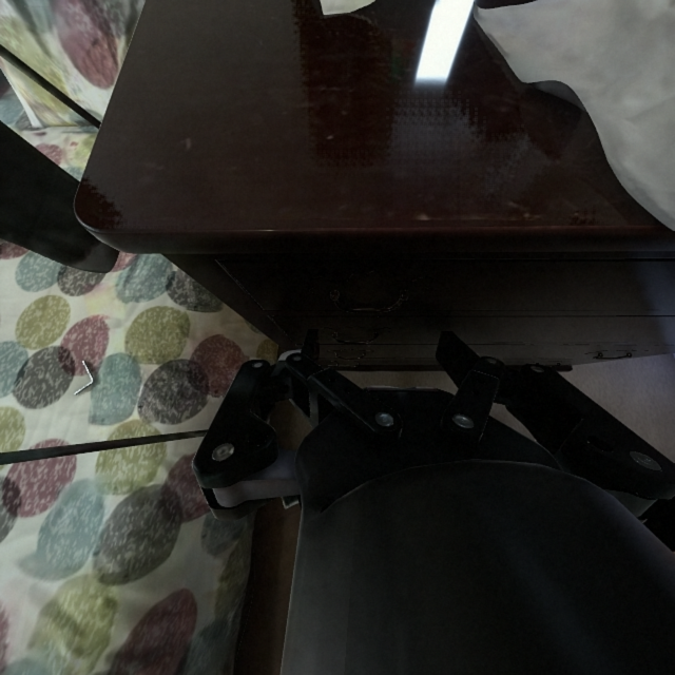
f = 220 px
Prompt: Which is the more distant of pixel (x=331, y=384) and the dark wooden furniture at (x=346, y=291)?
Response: The dark wooden furniture at (x=346, y=291)

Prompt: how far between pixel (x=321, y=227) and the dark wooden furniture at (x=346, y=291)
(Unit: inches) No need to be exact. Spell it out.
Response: Four inches

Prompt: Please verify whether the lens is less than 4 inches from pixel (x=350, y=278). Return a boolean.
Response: False

